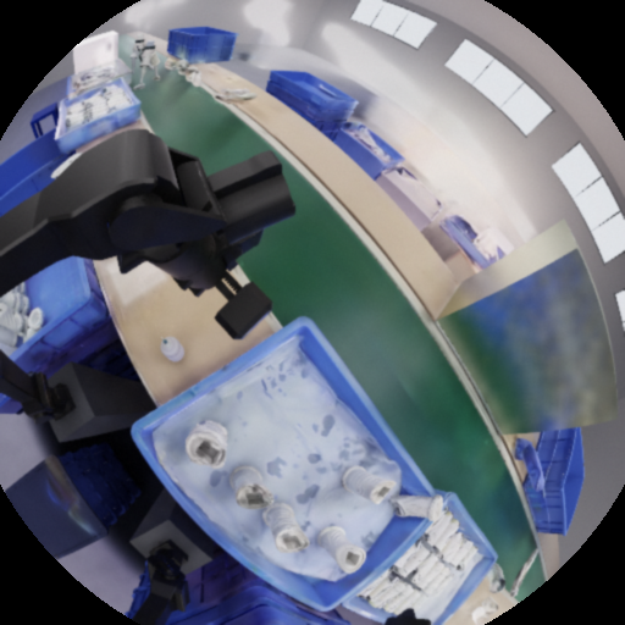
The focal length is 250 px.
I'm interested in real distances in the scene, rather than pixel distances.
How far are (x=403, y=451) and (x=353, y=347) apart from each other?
0.948 ft

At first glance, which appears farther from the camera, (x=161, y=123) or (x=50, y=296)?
(x=161, y=123)

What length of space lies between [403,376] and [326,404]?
263 mm

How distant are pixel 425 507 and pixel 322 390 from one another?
38.7 cm

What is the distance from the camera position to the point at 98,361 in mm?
593

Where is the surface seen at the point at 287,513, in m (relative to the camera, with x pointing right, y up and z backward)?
(-0.048, -0.388, -0.362)

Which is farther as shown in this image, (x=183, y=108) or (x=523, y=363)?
(x=183, y=108)

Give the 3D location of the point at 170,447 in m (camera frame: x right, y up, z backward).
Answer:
(-0.268, -0.255, -0.361)

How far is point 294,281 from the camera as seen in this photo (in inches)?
24.89

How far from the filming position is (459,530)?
0.48 metres

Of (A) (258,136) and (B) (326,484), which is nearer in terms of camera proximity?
(B) (326,484)

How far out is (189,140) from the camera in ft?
2.27

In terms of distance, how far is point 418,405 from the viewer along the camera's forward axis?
2.076 feet

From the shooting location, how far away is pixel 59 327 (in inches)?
13.67

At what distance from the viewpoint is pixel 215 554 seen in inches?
18.45

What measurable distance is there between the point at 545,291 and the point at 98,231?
760 millimetres

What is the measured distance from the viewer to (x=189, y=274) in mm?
199
